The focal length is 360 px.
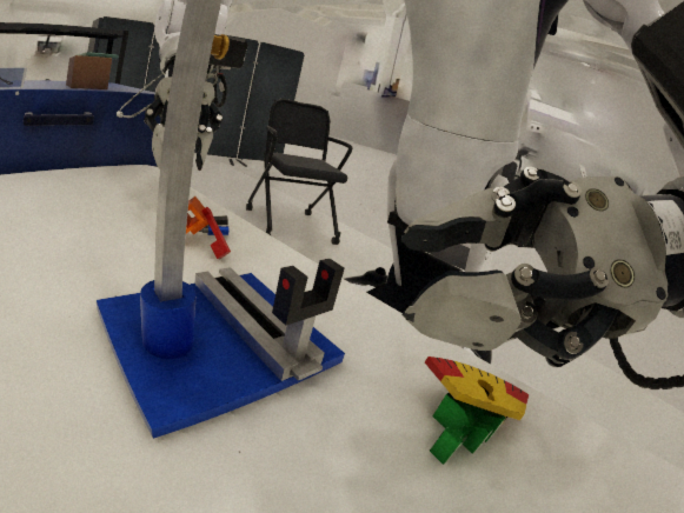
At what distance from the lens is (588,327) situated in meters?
0.118

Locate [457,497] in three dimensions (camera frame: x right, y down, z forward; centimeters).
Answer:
(7.3, 14.4, 17.4)

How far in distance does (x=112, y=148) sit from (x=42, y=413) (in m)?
0.617

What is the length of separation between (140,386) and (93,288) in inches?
5.26

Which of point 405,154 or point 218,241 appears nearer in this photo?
point 218,241

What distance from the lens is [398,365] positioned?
0.927 feet

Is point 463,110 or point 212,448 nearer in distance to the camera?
point 212,448

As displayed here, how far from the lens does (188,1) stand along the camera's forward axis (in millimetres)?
133

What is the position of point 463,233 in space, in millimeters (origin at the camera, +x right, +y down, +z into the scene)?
(58, -10, 162)

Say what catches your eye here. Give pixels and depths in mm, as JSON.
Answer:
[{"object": "orange block", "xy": [194, 207], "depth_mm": 352}, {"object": "green bracket", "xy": [476, 419], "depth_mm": 225}, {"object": "chair", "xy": [327, 174], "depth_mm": 2161}, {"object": "black u-shaped bracket", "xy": [319, 298], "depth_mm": 223}, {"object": "scale", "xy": [467, 380], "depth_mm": 232}]

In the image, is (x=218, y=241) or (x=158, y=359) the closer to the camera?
(x=158, y=359)

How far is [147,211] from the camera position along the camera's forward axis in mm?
430

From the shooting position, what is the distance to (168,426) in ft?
0.531

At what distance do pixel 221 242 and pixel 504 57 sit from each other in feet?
1.614

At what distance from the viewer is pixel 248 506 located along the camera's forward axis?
14.3cm

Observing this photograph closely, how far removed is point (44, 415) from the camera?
0.449 feet

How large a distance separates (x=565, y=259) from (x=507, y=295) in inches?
2.04

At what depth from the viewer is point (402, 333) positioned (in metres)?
0.328
